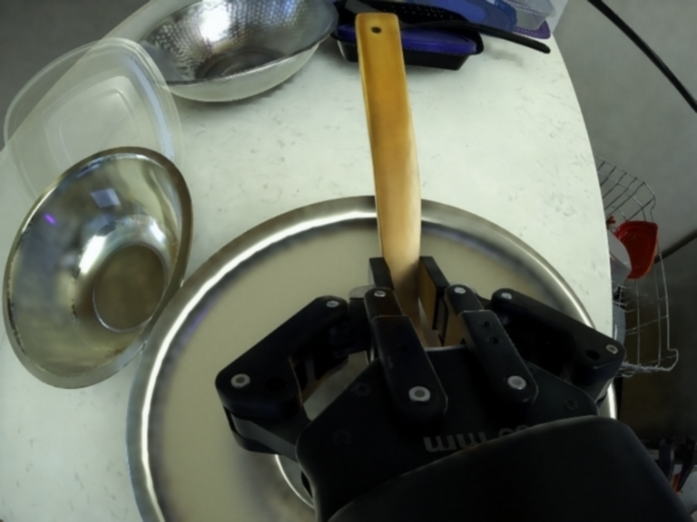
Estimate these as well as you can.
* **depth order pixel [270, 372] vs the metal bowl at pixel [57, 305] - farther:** The metal bowl at pixel [57, 305]
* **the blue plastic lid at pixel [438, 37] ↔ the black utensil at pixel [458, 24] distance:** 6.2 centimetres
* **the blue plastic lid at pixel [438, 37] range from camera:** 35.8 centimetres
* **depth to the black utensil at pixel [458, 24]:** 37.5 centimetres
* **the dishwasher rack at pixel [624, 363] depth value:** 44.8 centimetres
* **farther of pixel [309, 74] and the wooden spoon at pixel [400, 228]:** Pixel [309, 74]
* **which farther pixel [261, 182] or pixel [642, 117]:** Pixel [642, 117]
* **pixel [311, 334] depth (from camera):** 10.5 centimetres
